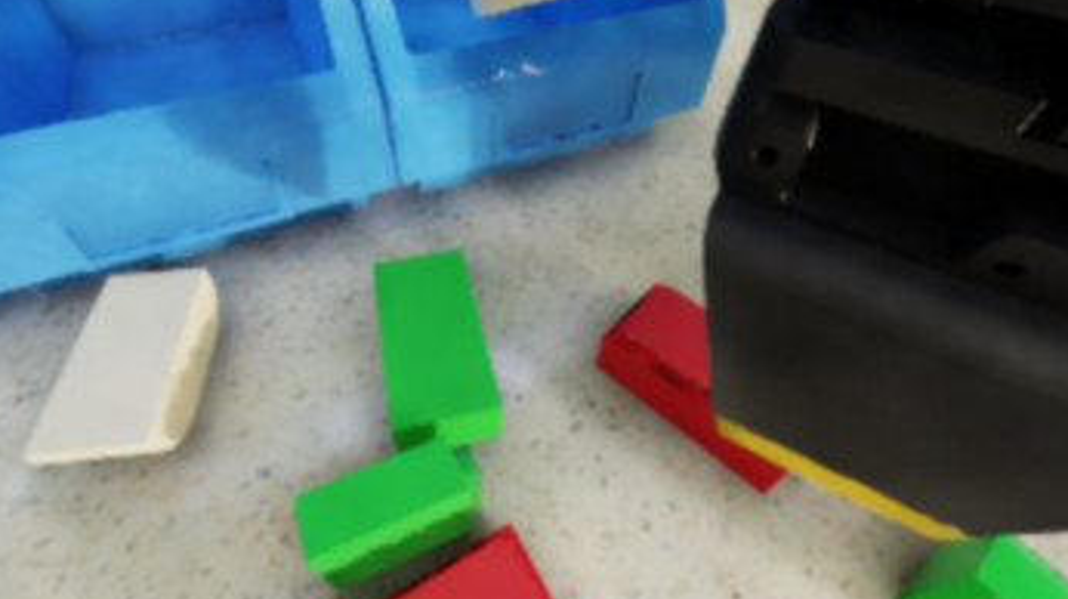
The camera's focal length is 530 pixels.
1. need width of the small green toy brick @ <378, 504>
Approx. 0.043 m
2. Which sits further from the lens, the block @ <149, 362> or the small green toy brick @ <378, 504>?
The block
3. I'd like the real length of the block @ <149, 362>, please.
Approx. 0.065 m
4. Tell me the distance from the viewpoint to the long green toy brick @ <452, 406>.
Approx. 0.151 m
5. From the long green toy brick @ <452, 406>, how far is the block @ <149, 362>?
Approx. 0.092 m
